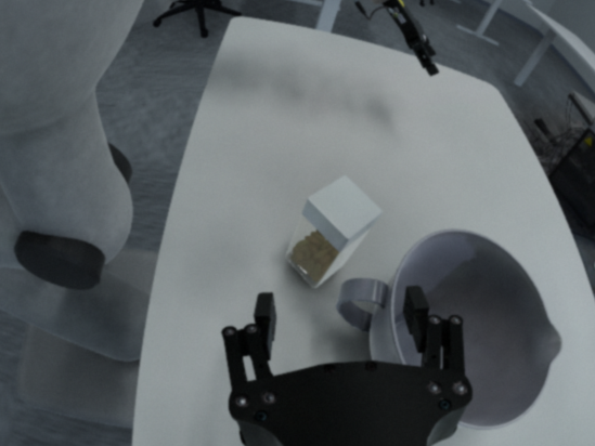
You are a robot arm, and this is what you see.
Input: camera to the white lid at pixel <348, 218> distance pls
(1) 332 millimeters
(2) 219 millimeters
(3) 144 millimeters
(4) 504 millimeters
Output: (1) 332 millimeters
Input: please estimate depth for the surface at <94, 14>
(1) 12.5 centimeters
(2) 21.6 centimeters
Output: (1) 12.5 centimeters
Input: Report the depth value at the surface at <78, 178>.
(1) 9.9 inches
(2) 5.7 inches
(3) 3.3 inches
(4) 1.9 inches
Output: (1) 9.9 inches
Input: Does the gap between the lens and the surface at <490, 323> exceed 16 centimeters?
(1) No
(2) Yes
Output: (2) Yes
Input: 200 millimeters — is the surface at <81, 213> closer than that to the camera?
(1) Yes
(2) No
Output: (2) No
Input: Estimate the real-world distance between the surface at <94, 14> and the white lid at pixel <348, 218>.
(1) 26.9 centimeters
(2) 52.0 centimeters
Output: (1) 26.9 centimeters
